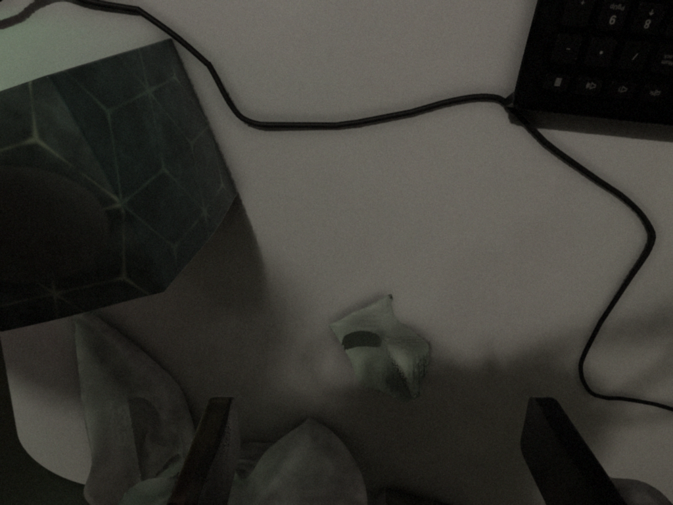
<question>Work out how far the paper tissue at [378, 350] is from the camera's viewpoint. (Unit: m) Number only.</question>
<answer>0.399</answer>
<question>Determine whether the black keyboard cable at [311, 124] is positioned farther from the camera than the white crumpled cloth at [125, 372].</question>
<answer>Nope</answer>
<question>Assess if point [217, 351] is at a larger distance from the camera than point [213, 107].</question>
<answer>Yep</answer>
